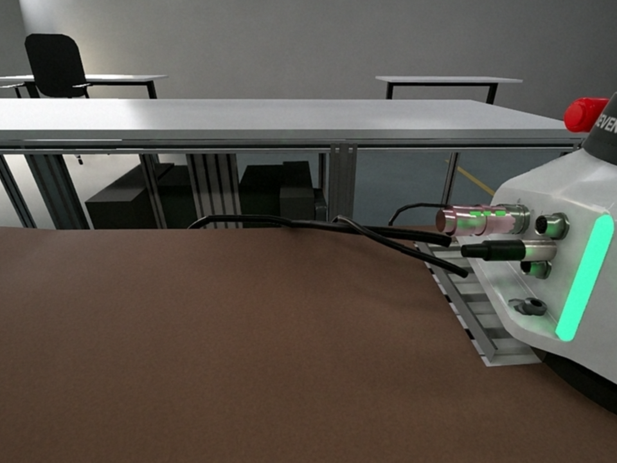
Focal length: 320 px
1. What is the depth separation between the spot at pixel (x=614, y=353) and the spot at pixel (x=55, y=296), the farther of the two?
0.108 m
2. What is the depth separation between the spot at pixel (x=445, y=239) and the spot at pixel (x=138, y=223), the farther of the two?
0.816 m
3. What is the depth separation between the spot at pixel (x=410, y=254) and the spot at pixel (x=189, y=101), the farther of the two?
1.273 m
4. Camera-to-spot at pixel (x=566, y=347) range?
0.181 m
